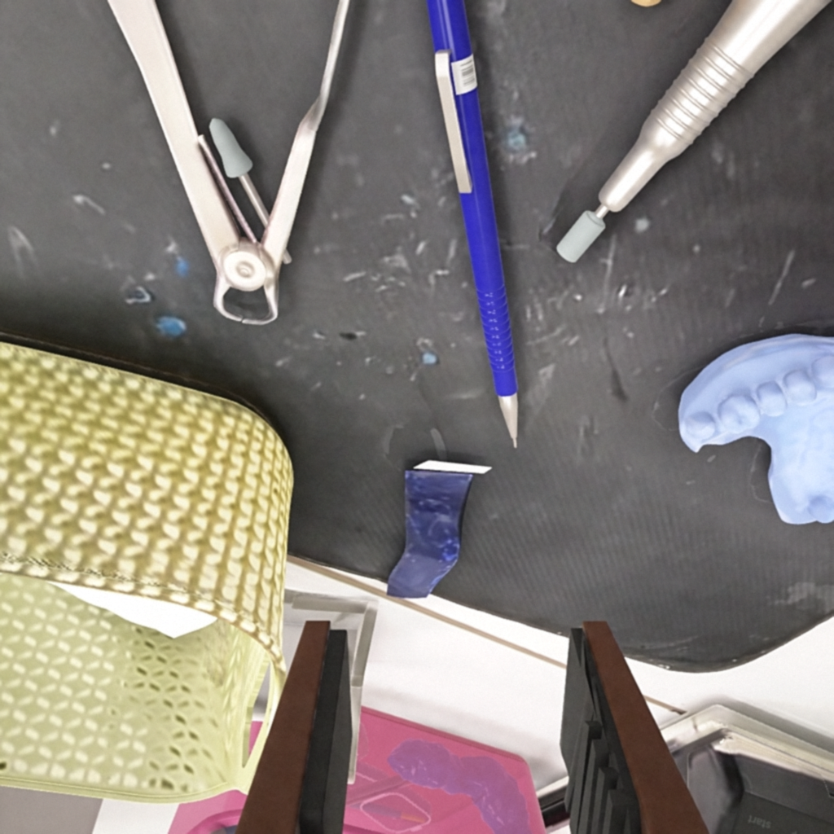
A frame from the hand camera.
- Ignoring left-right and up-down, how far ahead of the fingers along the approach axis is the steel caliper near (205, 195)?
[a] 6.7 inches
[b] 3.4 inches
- [b] 3.4 inches
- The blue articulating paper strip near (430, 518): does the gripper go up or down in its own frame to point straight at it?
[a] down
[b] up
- [a] down
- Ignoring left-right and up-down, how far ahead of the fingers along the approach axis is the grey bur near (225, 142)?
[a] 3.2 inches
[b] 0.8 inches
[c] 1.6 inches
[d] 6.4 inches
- [a] 3.2 inches
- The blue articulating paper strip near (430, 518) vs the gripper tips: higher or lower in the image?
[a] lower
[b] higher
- [b] higher
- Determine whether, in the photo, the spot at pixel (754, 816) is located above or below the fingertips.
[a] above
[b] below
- [b] below
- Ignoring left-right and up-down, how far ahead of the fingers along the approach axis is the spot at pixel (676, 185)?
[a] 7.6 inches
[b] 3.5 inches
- [b] 3.5 inches
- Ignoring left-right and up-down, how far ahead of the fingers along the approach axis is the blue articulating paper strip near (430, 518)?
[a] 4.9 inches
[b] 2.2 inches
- [a] 4.9 inches
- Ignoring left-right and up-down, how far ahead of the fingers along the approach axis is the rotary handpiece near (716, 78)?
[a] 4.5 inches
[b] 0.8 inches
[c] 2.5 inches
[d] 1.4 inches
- [c] 2.5 inches
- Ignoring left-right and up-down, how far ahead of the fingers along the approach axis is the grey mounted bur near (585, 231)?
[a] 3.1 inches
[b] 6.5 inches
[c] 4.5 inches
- [a] 3.1 inches
